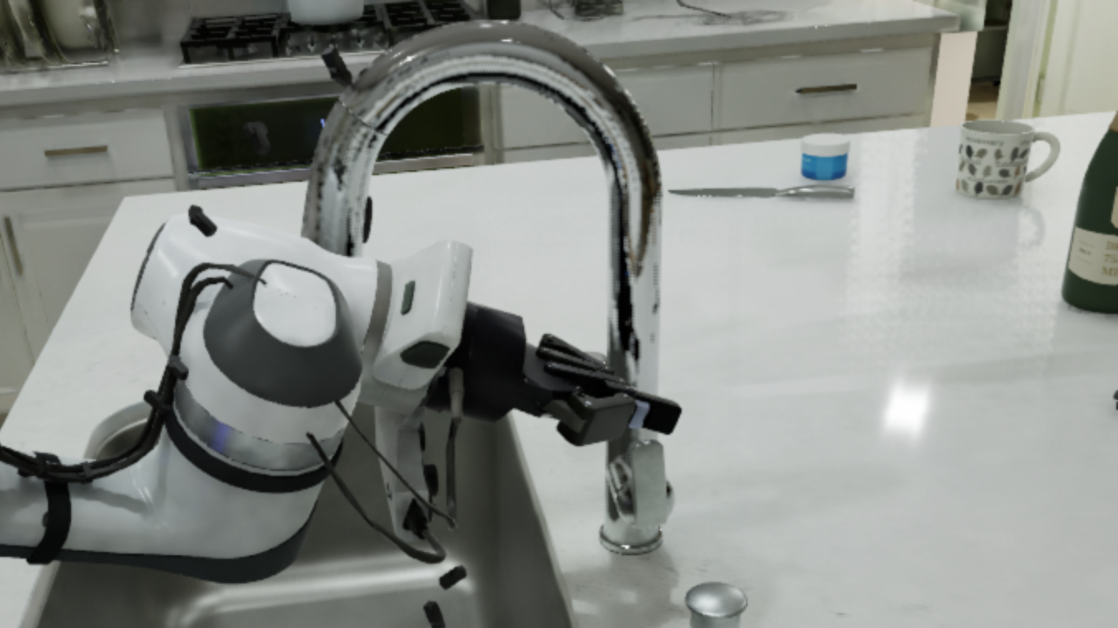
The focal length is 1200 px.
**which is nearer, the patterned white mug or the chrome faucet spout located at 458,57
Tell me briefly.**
Should be the chrome faucet spout.

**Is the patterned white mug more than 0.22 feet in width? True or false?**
true

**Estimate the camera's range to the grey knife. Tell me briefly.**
Approximately 5.6 feet.

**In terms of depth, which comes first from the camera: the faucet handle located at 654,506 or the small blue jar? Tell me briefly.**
Looks like the faucet handle.

